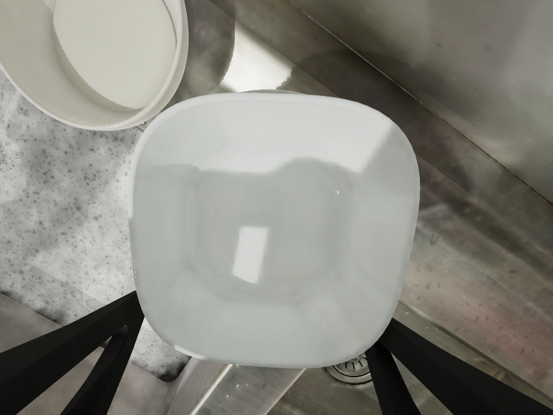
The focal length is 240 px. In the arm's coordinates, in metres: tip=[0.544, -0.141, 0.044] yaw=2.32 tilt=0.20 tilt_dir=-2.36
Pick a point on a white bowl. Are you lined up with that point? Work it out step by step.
White bowl: pixel (49, 35)
Where the gripper would land: (252, 302)
Offset right in the image ≈ -0.117 m
Offset up in the image ≈ 0.125 m
Image right, in the arm's axes = (cos(yaw), sin(yaw)) = (cos(2.32), sin(2.32)) = (-0.681, 0.732)
Image up, in the arm's axes = (-sin(yaw), cos(yaw)) = (-0.732, -0.681)
Move = offset right × image right + offset up × image up = -0.117 × (-0.681, 0.732) + 0.125 × (-0.732, -0.681) = (-0.012, -0.171) m
New position = tip + move = (0.544, -0.141) + (-0.012, -0.171) = (0.532, -0.312) m
Distance to move = √((-0.012)² + (-0.171)²) = 0.171 m
Lined up (within 0.02 m)? 0.171 ≥ 0.02, so no
